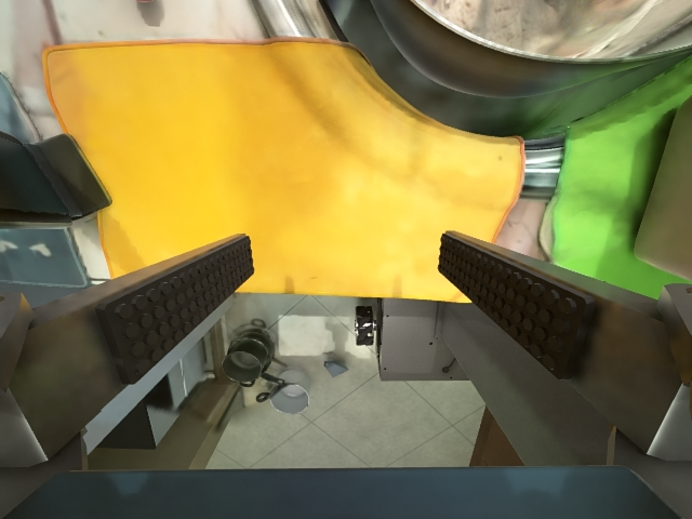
Question: Between the large round metal container near 487,69 and the black angular panel near 69,184, how far is it? Answer in metres. No need to be exact.
Answer: 0.33

Question: Which sits closer to the camera, the dark cooking pot near 249,367 or the dark flat slab near 48,218, in this frame?
Answer: dark flat slab

Question: what depth is the saucepan near 268,344 at
Answer in metres. No need to be exact.
Answer: 1.18

Question: camera to the large round metal container near 487,69 distance pls
Answer in metres. No need to be exact.
Answer: 0.15

Question: Which is more close to camera, point 321,22 or the black angular panel near 69,184?
Answer: point 321,22

Question: depth of point 238,254
Answer in metres. No need to be exact.
Answer: 0.10

Question: I want to know how far point 466,191 is from the dark flat slab near 48,218. Answer in metres. No need to be exact.
Answer: 0.32

